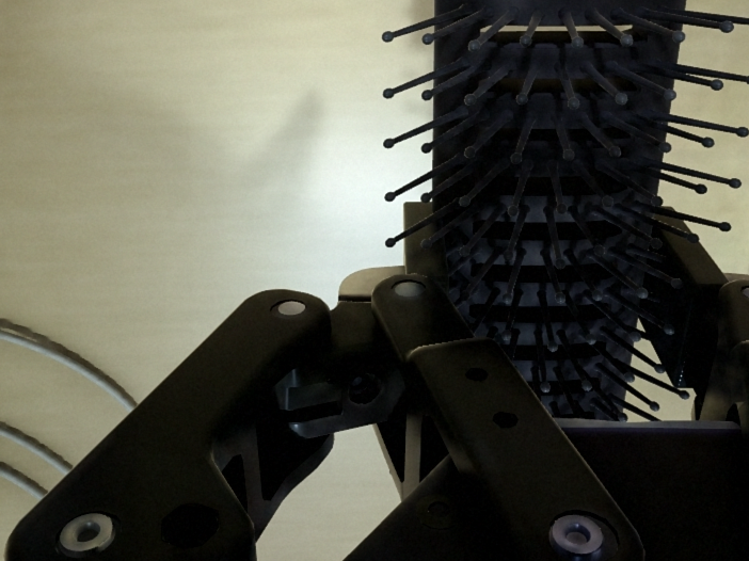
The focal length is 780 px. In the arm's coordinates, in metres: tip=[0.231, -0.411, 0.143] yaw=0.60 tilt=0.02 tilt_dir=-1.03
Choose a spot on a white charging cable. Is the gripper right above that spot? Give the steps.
White charging cable: at (29, 343)
Spot straight below the gripper: (496, 141)
Error right in the picture ≈ -0.150 m
Error up in the picture ≈ -0.072 m
Picture right, in the arm's axes = (cos(yaw), sin(yaw)) = (cos(0.60), sin(0.60)) = (0.825, 0.565)
Picture up, in the arm's axes = (-sin(yaw), cos(yaw)) = (-0.565, 0.825)
Move = error right × picture right + error up × picture up = -0.150 × (0.825, 0.565) + (-0.072) × (-0.565, 0.825) = (-0.083, -0.144) m
Goal = tip + move = (0.231, -0.411) + (-0.083, -0.144) = (0.148, -0.555) m
Length of the move = √((-0.083)² + (-0.144)²) = 0.166 m
Lined up (within 0.02 m)? 0.166 ≥ 0.02, so no
